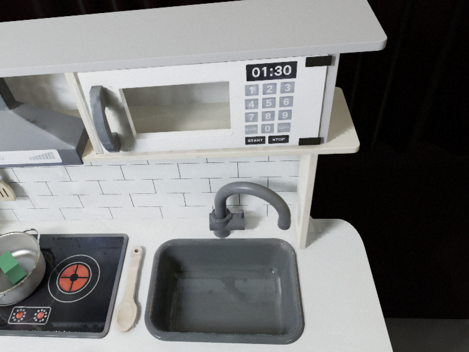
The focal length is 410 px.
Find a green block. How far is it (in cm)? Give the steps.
Position in the image: (17, 273)
Opposite edges: (1, 255), (20, 279)
Apparent span = sqrt((20 - 1)^2 + (279 - 255)^2) = 31 px
True span ≈ 5.2 cm
Distance = focal length * true span / apparent span = 410 * 5.2 / 31 = 68.8 cm
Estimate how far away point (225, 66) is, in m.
0.428
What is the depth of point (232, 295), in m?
0.716
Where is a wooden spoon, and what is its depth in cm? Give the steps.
Position in the image: (129, 313)
Opposite edges: (121, 332), (142, 249)
Apparent span = sqrt((142 - 121)^2 + (332 - 249)^2) = 86 px
True span ≈ 14.4 cm
Distance = focal length * true span / apparent span = 410 * 14.4 / 86 = 68.7 cm
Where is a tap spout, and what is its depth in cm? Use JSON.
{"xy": [260, 193], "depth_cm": 61.9}
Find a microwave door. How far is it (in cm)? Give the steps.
Position in the image: (210, 119)
Opposite edges: (91, 115), (322, 99)
Apparent span = sqrt((322 - 91)^2 + (115 - 99)^2) = 232 px
True span ≈ 25.5 cm
Distance = focal length * true span / apparent span = 410 * 25.5 / 232 = 45.1 cm
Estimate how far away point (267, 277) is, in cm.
73.2
